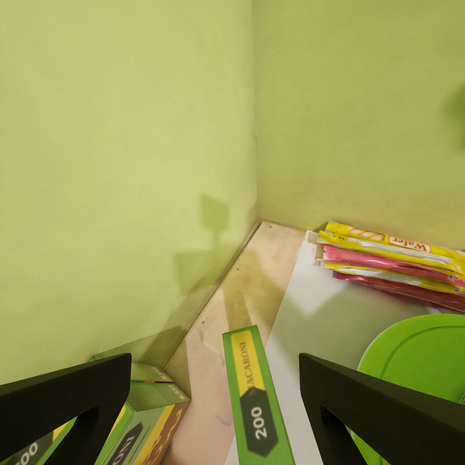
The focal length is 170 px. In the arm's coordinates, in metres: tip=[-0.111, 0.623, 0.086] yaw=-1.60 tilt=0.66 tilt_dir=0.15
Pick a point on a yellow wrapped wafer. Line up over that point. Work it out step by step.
Yellow wrapped wafer: at (387, 275)
Going straight down, the gripper lands at: (241, 379)
Gap right in the picture ≈ 0.251 m
Gap up in the picture ≈ 0.139 m
Picture right, in the arm's axes = (cos(yaw), sin(yaw)) = (cos(-1.60), sin(-1.60)) = (-0.029, -1.000)
Picture up, in the arm's axes = (-sin(yaw), cos(yaw)) = (1.000, -0.029)
Move = gap right × picture right + gap up × picture up = 0.251 × (-0.029, -1.000) + 0.139 × (1.000, -0.029) = (0.132, -0.255) m
Goal = tip + move = (-0.111, 0.623) + (0.132, -0.255) = (0.021, 0.368) m
Length of the move = √(0.132² + (-0.255)²) = 0.287 m
Lined up to begin with (within 0.02 m)? 0.287 ≥ 0.02, so no
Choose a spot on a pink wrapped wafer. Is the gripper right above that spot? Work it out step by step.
Pink wrapped wafer: at (460, 304)
Going straight down, the gripper lands at: (241, 379)
Gap right in the picture ≈ 0.332 m
Gap up in the picture ≈ 0.091 m
Picture right, in the arm's axes = (cos(yaw), sin(yaw)) = (cos(-1.60), sin(-1.60)) = (-0.029, -1.000)
Picture up, in the arm's axes = (-sin(yaw), cos(yaw)) = (1.000, -0.029)
Move = gap right × picture right + gap up × picture up = 0.332 × (-0.029, -1.000) + 0.091 × (1.000, -0.029) = (0.081, -0.335) m
Goal = tip + move = (-0.111, 0.623) + (0.081, -0.335) = (-0.030, 0.288) m
Length of the move = √(0.081² + (-0.335)²) = 0.345 m
Lined up (within 0.02 m)? 0.345 ≥ 0.02, so no
